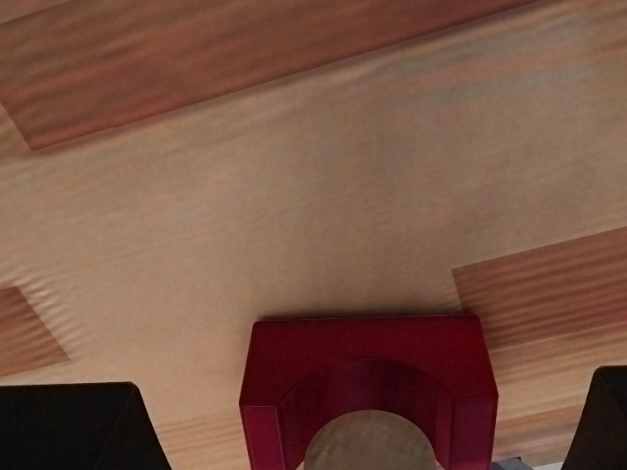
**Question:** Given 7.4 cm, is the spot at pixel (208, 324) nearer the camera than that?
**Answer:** No

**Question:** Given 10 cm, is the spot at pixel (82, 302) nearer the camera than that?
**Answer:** No

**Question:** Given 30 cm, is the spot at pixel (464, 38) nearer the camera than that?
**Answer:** Yes

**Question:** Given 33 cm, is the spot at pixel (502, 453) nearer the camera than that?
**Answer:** Yes

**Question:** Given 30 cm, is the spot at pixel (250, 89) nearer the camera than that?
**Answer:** Yes

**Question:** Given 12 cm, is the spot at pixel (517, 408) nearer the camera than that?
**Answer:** No

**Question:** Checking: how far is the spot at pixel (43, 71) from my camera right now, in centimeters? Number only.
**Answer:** 14.5

